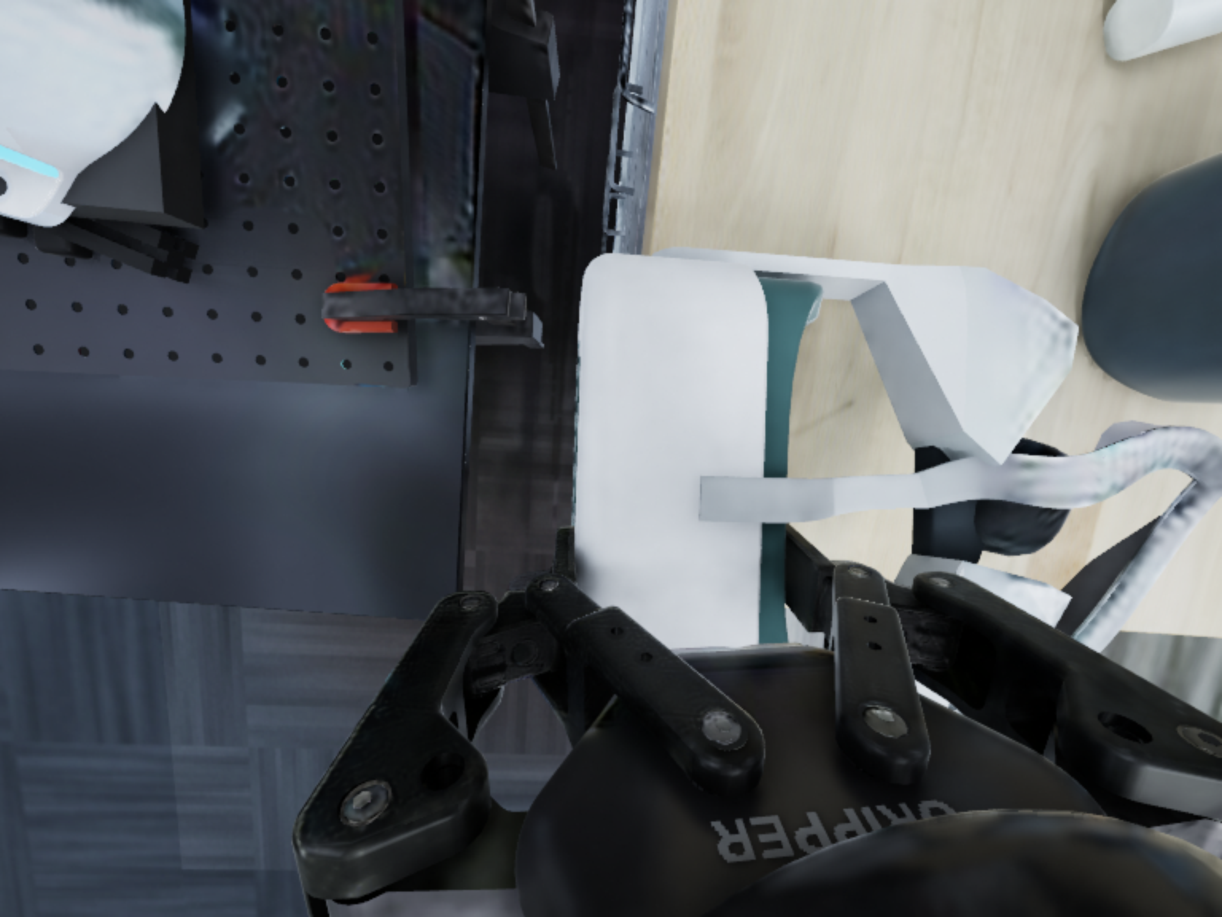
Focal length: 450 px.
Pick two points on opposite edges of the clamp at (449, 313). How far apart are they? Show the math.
Physical size ≈ 13.2 cm
Endpoints: (323, 306), (539, 319)
Apparent size = √((539 − 323)² + (319 − 306)²) = 216 px
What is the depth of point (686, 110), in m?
0.251
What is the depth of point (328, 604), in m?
0.309
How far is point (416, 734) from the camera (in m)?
0.070
